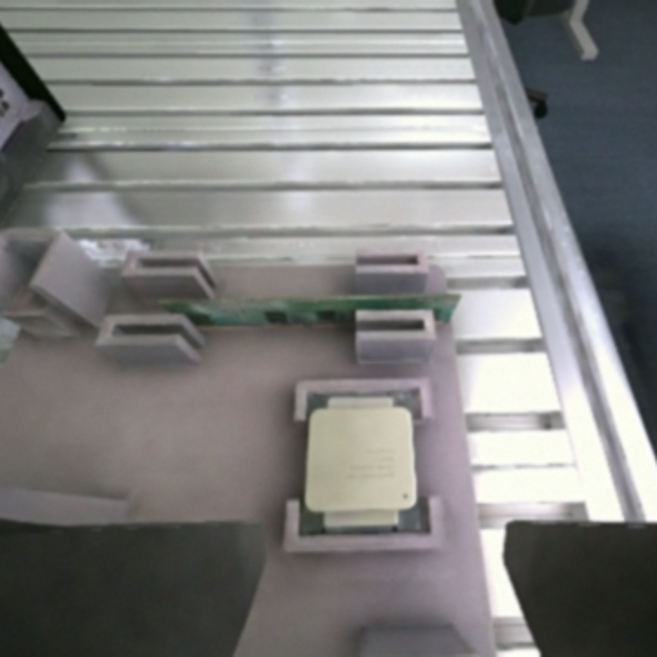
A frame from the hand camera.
Sideways, where's the spot at pixel (453, 451) compared to the fingertips? Measure in centimetres. A rough figure will do. Answer: right by 3
Compared with the jaws, is the green ram stick at (327, 309) on the left or the right? Answer: left
Would a 9 centimeters advance of the TCP along its approach vector fall short of the silver cpu chip at (336, 493)? Answer: No
